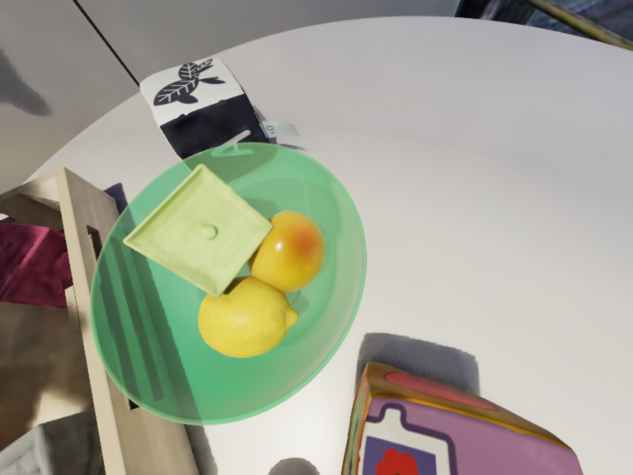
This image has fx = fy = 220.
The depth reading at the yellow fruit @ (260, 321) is 5 in.
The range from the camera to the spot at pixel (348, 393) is 6 in.
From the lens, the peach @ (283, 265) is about 6 in away.
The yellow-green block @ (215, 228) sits 5 in from the camera.
